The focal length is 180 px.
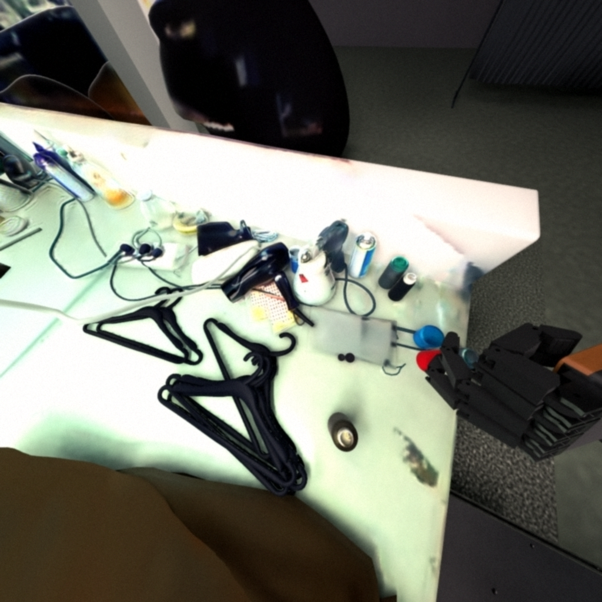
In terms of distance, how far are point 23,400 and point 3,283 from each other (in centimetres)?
49.9

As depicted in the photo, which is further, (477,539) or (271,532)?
(477,539)

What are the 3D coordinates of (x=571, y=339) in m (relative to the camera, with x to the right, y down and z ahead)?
(0.262, 0.037, 0.177)

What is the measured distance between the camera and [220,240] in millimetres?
603

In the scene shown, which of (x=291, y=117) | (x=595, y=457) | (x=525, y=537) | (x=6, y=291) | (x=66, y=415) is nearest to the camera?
(x=66, y=415)

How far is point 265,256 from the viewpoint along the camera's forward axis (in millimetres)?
512

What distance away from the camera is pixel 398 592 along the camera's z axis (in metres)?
0.30

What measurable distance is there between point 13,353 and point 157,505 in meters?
0.65

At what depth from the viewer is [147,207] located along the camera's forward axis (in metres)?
0.63

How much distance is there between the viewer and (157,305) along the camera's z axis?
54.8 centimetres

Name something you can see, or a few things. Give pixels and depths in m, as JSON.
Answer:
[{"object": "flat grey rectangle", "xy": [358, 337], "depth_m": 0.459}, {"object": "hanger", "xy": [167, 310], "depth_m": 0.544}, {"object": "dark cylinder", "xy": [393, 277], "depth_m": 0.466}]

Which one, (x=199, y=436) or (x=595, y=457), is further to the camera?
(x=595, y=457)

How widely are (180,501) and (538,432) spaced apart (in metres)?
0.53

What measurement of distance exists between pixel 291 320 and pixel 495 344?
383mm

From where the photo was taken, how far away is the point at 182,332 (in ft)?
1.68

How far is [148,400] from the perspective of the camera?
451mm

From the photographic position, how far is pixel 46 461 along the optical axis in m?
0.35

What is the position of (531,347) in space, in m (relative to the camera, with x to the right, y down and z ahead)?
(0.228, 0.046, 0.182)
